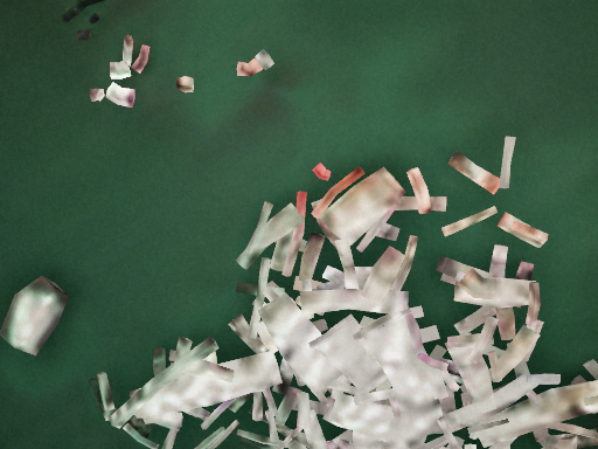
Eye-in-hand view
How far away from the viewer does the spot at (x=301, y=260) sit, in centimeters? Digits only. 14.0
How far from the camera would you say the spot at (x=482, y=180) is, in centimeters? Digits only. 13.5
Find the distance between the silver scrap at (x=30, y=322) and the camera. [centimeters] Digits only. 14.6
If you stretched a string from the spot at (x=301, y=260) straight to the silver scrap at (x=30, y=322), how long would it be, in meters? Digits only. 0.061
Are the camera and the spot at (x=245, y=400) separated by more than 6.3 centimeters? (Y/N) Y
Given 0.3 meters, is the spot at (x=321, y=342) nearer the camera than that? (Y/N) Y
